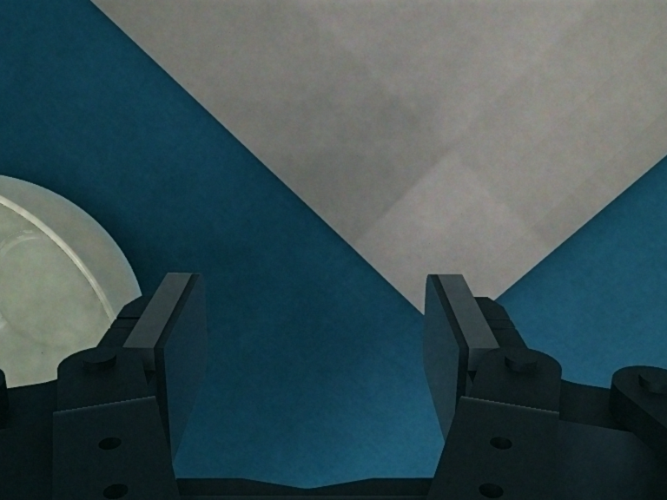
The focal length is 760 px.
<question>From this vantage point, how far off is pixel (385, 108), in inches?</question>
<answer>The depth is 9.8 inches.</answer>
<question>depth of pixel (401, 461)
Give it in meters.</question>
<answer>Around 0.297 meters.</answer>
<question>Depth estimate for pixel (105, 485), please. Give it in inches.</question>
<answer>About 3.0 inches.</answer>
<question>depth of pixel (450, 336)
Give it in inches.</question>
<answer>Looks like 5.1 inches.</answer>
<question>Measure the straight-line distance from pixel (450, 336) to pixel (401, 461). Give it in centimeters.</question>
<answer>Straight line: 18.2 centimeters.</answer>
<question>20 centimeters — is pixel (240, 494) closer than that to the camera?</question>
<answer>yep</answer>
